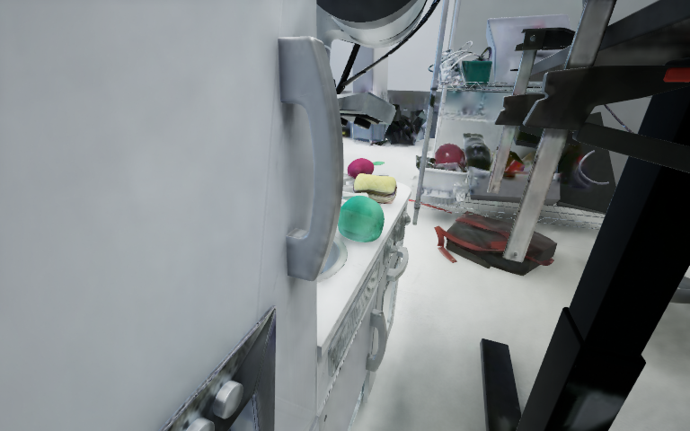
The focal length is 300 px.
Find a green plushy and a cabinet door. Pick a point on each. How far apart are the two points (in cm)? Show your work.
Green plushy: pixel (367, 218), depth ≈ 41.0 cm
Cabinet door: pixel (351, 376), depth ≈ 41.1 cm
Gap in the image plane ≈ 22.1 cm
Depth gap = 41.1 - 41.0 = 0.1 cm
Straight-line distance = sqrt(gap in the image plane^2 + depth gap^2) = sqrt(22.1^2 + 0.1^2) = 22.1 cm
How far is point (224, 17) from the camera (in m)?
0.101
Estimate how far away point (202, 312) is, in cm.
11.4
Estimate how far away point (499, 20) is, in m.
1.264
